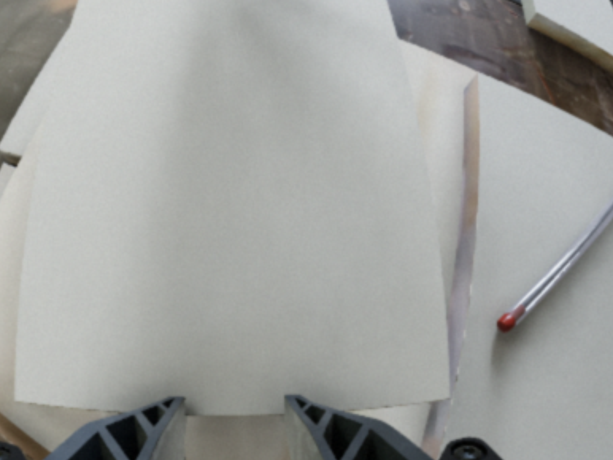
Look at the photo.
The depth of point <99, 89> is 12.1 centimeters.
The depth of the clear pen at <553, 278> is 16.7 centimeters.
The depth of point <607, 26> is 31.7 centimeters.
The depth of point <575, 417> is 15.8 centimeters.
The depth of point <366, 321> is 11.4 centimeters.
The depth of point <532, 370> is 16.1 centimeters.
